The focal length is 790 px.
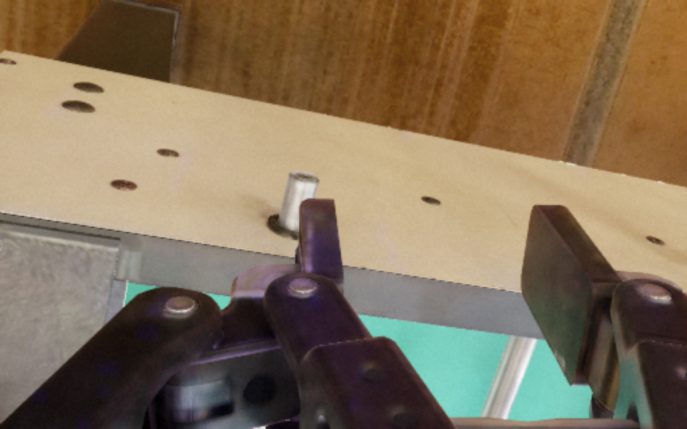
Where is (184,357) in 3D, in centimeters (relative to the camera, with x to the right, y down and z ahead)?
(-2.2, 2.0, 10.9)

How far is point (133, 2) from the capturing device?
107.1 cm

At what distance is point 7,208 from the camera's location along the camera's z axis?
1.144 ft

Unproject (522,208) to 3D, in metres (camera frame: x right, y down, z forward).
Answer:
(0.123, -0.004, 0.545)

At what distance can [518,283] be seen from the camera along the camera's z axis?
0.415 meters

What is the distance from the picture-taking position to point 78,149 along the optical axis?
1.438ft

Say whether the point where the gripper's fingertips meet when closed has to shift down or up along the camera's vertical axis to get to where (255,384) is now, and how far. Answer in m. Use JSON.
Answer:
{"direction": "down", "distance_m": 0.021}

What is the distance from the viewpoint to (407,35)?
1.217 m

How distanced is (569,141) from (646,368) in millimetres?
1287

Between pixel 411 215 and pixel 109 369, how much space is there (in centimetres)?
38.0

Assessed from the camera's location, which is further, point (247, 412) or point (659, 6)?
point (659, 6)

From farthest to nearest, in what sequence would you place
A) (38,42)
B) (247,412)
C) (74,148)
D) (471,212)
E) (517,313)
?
1. (38,42)
2. (471,212)
3. (74,148)
4. (517,313)
5. (247,412)

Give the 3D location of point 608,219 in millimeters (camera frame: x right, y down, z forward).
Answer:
(192, 3, 573)

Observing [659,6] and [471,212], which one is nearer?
[471,212]

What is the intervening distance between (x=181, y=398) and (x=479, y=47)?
118.8 centimetres

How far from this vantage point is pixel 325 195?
47.0 centimetres

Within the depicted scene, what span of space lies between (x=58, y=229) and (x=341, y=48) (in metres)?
0.904

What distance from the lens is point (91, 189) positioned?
1.283 feet

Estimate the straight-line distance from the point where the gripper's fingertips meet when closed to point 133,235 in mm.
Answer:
218

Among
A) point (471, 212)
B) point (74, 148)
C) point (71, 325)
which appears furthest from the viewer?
point (471, 212)

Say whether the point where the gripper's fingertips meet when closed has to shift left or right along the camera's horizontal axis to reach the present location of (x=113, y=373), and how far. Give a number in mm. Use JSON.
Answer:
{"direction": "left", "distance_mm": 48}

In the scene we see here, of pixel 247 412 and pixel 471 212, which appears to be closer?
pixel 247 412

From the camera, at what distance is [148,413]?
126 millimetres

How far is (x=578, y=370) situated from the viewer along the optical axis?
0.463 ft

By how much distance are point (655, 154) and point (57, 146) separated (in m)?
1.169

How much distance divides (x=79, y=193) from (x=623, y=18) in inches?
43.07

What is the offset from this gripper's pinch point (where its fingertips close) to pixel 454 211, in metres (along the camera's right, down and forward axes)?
(0.052, -0.007, 0.329)
